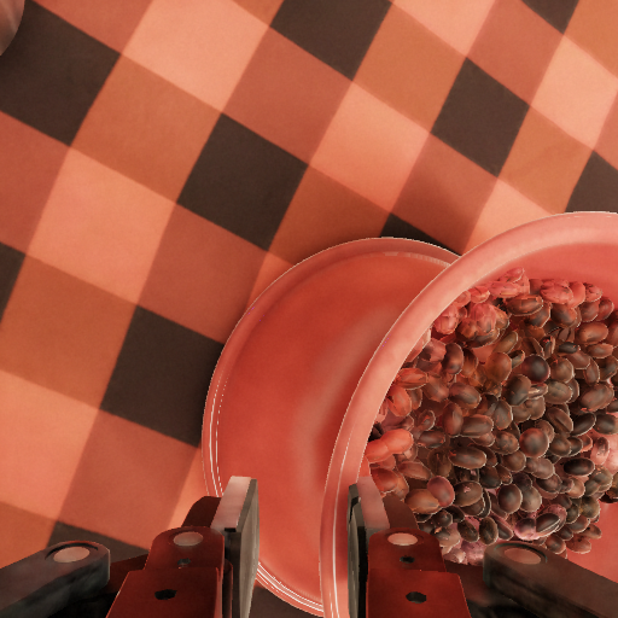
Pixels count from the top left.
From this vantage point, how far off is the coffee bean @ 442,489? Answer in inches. Approximately 6.9 in
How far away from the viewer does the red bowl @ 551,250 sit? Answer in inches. Approximately 6.9 in
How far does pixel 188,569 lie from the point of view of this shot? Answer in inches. Approximately 3.3 in
